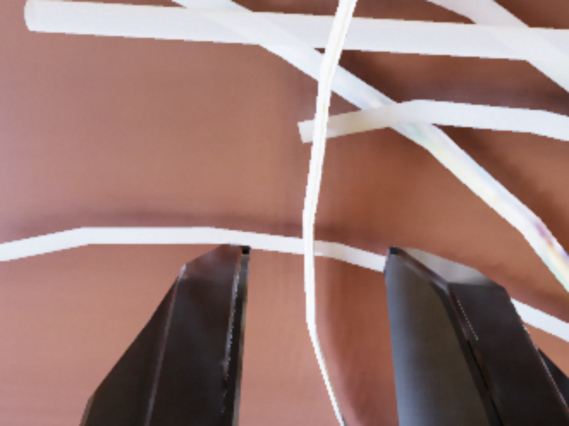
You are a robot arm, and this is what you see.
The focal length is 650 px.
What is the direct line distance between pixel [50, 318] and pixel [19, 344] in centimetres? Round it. Straight line: 1 centimetre.
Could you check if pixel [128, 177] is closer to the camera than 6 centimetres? nope
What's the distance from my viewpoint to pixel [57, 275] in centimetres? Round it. Somewhere near 14 centimetres.
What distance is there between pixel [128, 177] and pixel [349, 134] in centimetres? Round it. approx 5 centimetres
